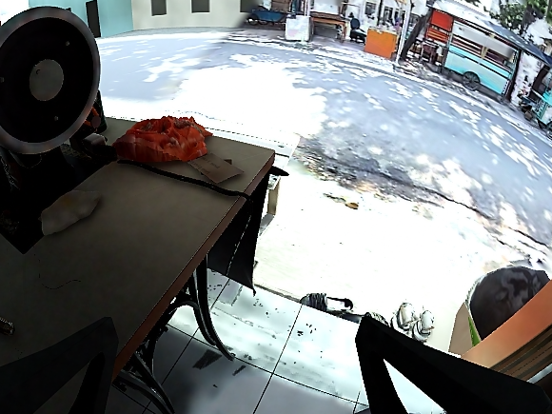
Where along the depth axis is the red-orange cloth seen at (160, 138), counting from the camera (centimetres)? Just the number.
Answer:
33
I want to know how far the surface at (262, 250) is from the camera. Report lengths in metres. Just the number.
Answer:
1.36
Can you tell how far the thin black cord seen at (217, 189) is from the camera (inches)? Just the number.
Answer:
12
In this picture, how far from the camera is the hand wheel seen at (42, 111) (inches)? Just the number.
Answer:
8
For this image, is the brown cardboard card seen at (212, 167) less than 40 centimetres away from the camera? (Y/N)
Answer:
Y
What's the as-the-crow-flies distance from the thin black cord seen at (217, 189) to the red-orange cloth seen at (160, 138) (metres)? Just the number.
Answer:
0.11
